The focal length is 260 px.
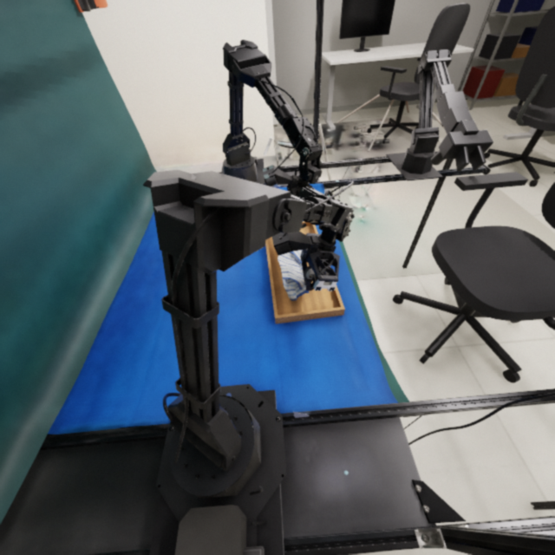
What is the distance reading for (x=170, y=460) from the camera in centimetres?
36.5

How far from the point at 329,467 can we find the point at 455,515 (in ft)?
0.625

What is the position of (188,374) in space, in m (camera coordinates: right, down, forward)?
(-0.092, 0.100, 0.270)

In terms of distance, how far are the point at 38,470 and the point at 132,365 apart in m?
0.216

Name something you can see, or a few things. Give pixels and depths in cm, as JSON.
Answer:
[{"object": "wooden tray wall", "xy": [335, 312], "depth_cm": 63.0}]

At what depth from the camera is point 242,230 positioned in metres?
0.176

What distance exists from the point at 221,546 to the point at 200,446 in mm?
127

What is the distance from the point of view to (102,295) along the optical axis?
0.716m

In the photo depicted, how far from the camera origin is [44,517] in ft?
1.386

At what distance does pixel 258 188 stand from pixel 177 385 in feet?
0.731

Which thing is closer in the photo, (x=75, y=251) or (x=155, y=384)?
(x=155, y=384)

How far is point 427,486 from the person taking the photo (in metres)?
0.413

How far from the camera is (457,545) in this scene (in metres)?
0.315

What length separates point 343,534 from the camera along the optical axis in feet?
1.223

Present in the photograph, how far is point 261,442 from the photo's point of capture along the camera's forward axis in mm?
435

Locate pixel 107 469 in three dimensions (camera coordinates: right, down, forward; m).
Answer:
(-0.301, 0.341, 0.461)

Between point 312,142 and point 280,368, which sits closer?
point 280,368
